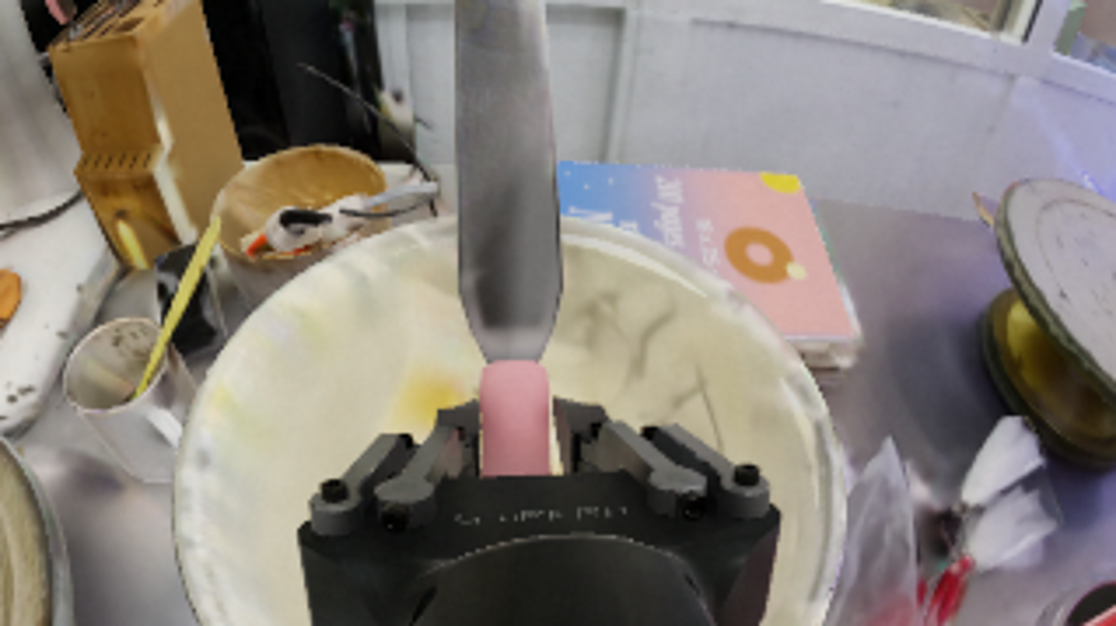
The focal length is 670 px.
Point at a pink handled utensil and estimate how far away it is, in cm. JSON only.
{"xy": [516, 410], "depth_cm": 22.3}
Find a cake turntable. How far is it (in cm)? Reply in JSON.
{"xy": [1114, 358], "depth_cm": 32.3}
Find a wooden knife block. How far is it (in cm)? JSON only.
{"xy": [127, 131], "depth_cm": 48.1}
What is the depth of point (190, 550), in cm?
18.2
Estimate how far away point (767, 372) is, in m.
0.234
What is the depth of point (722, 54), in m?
1.025
